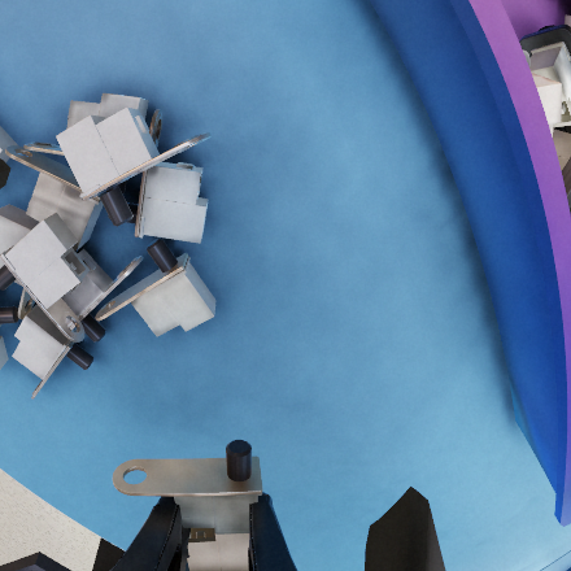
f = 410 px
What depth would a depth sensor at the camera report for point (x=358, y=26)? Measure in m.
~0.108m
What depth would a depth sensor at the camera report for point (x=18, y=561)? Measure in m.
~0.216m
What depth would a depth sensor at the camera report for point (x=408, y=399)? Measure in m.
~0.166m
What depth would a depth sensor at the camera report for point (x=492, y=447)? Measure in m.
~0.187m
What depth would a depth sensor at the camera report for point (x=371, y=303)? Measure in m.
~0.146m
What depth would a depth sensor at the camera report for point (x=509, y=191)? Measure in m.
~0.091m
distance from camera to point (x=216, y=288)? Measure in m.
~0.138m
